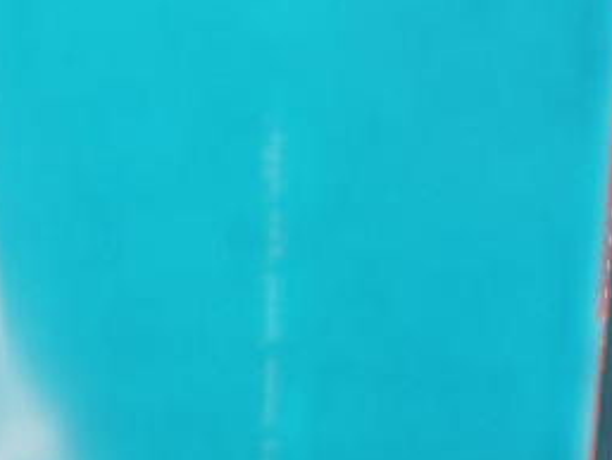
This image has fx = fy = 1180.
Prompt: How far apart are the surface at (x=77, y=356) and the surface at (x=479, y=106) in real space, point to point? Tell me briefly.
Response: Roughly 0.038 m.

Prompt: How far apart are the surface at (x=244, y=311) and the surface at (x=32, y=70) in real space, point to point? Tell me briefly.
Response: Roughly 0.026 m.

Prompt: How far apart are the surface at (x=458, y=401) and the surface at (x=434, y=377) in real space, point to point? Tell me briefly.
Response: Roughly 0.003 m.

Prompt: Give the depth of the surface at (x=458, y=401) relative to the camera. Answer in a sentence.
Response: I'd say 0.099 m.

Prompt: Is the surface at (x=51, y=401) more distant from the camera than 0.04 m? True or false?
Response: True

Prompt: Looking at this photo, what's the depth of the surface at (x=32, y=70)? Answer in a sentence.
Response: I'd say 0.091 m.

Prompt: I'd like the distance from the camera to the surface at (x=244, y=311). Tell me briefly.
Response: 0.096 m.

